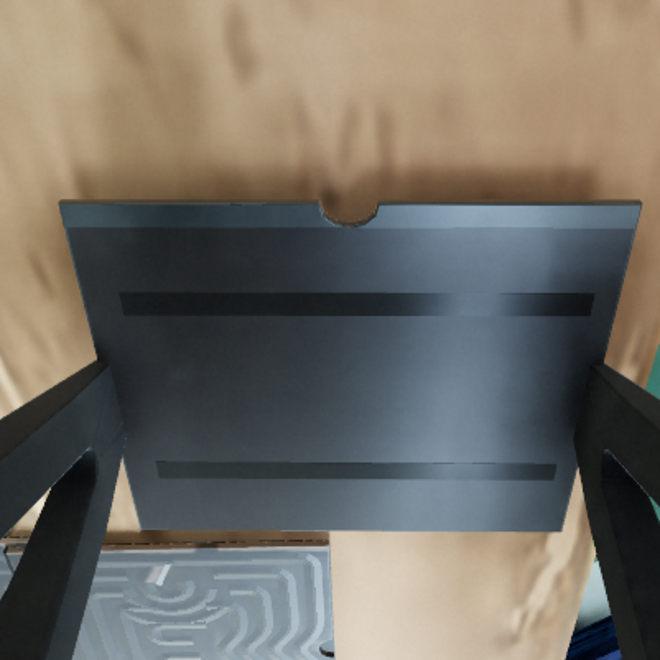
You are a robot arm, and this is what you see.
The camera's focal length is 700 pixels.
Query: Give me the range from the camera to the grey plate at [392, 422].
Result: Estimated at 119 mm.
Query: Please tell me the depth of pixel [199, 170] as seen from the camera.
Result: Its depth is about 106 mm.
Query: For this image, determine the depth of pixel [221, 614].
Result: Roughly 171 mm from the viewpoint.
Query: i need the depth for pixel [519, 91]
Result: Somewhere near 97 mm.
